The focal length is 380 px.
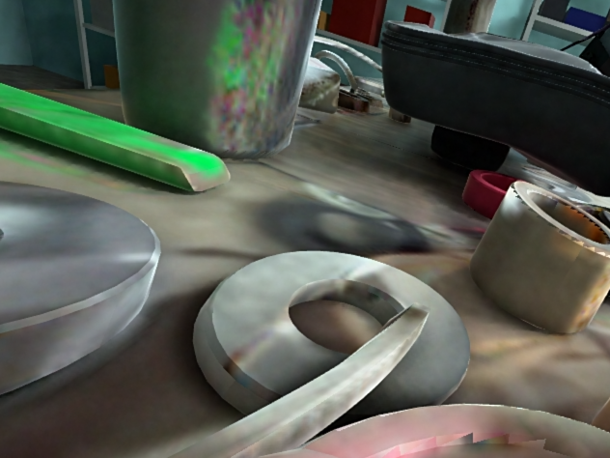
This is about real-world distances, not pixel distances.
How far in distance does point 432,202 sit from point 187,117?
0.287 ft

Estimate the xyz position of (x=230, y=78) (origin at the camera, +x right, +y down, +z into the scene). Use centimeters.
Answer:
(-1.7, -4.4, 13.3)

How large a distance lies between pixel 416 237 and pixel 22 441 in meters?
0.09

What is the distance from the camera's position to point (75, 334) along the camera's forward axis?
5.6cm

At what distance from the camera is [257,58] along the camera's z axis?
0.431 feet

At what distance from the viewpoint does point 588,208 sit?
0.11 meters

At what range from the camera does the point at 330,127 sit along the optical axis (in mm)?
235

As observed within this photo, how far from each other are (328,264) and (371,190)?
7.1 cm

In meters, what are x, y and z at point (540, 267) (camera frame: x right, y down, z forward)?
(0.053, 0.008, 0.072)

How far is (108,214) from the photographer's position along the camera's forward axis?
3.10 inches

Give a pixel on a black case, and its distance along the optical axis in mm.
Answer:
(580, 112), 127 mm

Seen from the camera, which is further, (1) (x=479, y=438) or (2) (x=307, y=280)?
(2) (x=307, y=280)

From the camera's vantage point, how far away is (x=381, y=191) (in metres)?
0.15

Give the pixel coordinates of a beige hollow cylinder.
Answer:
(534, 240)

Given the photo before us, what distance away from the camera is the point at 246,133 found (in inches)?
5.60

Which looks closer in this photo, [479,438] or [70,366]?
[479,438]

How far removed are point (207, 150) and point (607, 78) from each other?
0.476ft

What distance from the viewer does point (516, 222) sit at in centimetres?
7.9

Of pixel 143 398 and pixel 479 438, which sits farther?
pixel 143 398
